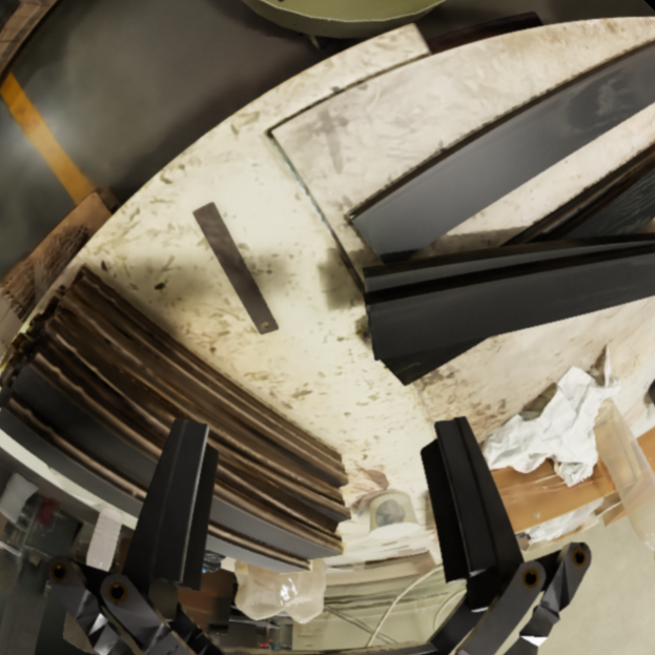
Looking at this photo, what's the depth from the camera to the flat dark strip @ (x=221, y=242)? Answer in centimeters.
24.4 cm
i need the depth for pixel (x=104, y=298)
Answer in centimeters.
25.0 cm
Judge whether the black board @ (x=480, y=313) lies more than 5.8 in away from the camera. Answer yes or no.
yes
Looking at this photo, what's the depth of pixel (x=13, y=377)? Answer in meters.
0.153 m
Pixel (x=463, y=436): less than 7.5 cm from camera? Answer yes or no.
no
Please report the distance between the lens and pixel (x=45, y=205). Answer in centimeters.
89.9 cm
